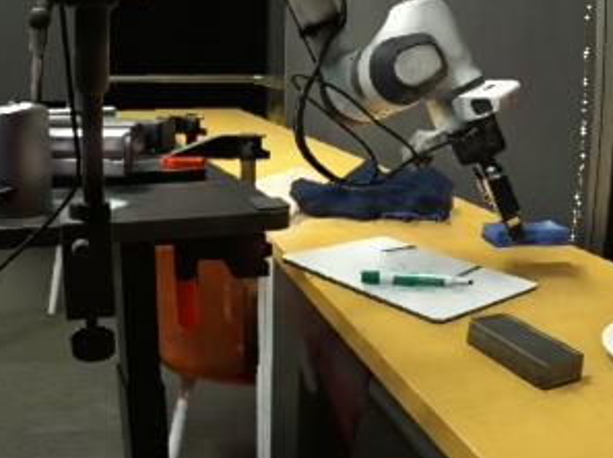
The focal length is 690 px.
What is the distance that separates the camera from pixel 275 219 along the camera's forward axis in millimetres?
542

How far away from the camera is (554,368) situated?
584 millimetres

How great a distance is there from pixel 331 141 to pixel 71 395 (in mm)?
1224

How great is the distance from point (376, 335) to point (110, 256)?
0.340 m

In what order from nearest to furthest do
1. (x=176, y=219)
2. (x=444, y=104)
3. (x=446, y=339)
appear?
(x=176, y=219), (x=446, y=339), (x=444, y=104)

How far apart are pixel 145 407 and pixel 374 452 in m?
1.132

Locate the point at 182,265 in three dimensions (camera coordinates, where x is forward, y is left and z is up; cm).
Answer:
(67.8, 12.3, -3.7)

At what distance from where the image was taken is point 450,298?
81.3cm

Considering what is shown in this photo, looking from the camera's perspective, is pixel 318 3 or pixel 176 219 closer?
pixel 176 219

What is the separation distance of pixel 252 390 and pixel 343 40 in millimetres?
1465

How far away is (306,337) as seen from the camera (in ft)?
3.819

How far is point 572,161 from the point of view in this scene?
1128 millimetres

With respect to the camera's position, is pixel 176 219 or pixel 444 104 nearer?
pixel 176 219

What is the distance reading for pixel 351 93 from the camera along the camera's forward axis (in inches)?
34.26

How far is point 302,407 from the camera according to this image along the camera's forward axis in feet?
3.931

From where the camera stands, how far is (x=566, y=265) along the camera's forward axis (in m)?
0.963

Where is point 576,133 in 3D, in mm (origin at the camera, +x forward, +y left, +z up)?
(1110, -465, 157)
